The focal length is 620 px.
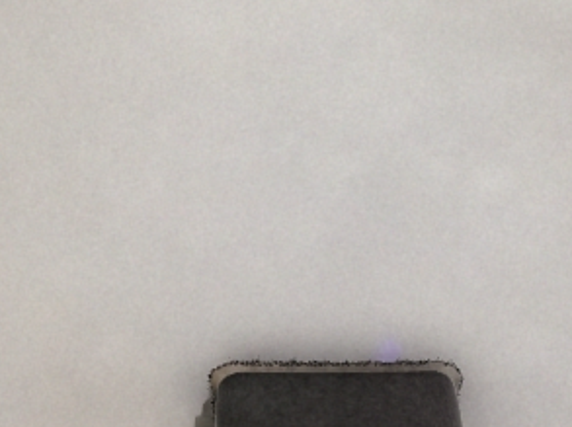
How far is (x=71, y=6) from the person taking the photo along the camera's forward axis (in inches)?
4.00

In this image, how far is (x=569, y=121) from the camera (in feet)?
0.347

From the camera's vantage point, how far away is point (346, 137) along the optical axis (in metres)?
0.109

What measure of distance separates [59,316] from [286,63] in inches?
2.81

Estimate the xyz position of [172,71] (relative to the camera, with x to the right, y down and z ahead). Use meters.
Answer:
(-0.020, -0.025, 0.106)

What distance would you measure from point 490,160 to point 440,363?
4.5 cm

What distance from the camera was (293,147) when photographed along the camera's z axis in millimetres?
110

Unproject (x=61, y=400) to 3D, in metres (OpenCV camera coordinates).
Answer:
(-0.053, 0.044, 0.136)

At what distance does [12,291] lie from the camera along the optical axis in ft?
0.409

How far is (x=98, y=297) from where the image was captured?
0.124m

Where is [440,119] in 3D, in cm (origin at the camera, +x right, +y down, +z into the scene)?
(2.7, -1.7, 10.7)

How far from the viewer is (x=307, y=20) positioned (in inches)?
4.00

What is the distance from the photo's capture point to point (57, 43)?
0.104 metres

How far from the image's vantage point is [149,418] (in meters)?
0.136

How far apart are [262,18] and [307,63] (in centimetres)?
1.1

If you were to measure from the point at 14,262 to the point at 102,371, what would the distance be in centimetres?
3.1
